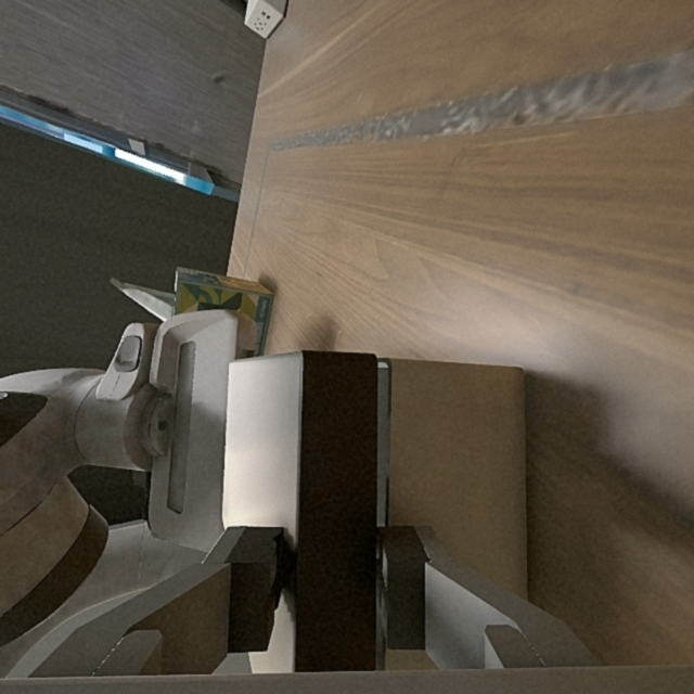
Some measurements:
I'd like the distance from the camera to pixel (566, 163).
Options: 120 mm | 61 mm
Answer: 120 mm
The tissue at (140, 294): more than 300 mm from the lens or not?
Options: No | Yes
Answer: Yes
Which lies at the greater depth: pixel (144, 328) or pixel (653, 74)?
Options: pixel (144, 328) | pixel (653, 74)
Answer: pixel (144, 328)
